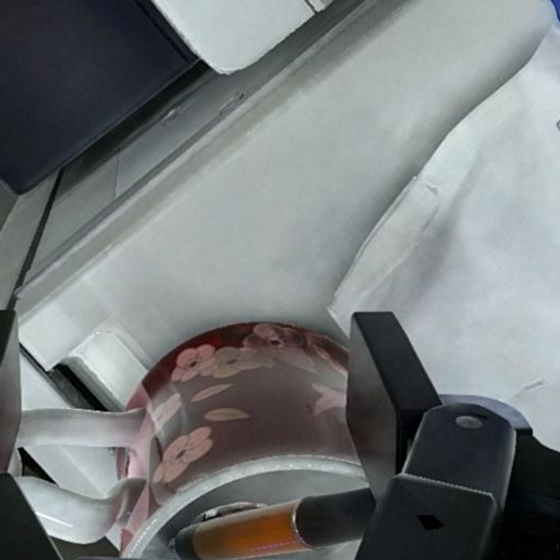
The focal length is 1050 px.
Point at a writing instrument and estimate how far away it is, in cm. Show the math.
Position in the image: (258, 538)
Opposite edges: (270, 506), (275, 554)
Apparent span = √((275 − 270)² + (554 − 506)²) = 48 px
Real span ≈ 1.2 cm
Depth = focal length × real span / apparent span = 1050 × 1.2 / 48 = 26.2 cm
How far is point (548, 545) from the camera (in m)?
0.132
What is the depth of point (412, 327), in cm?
32.4
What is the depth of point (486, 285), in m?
0.323
